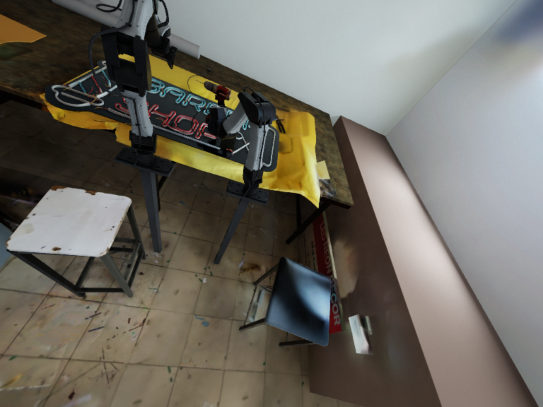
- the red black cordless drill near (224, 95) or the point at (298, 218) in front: The red black cordless drill near (224, 95).
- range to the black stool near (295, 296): 3.7 feet.
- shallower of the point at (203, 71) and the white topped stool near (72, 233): The white topped stool near (72, 233).
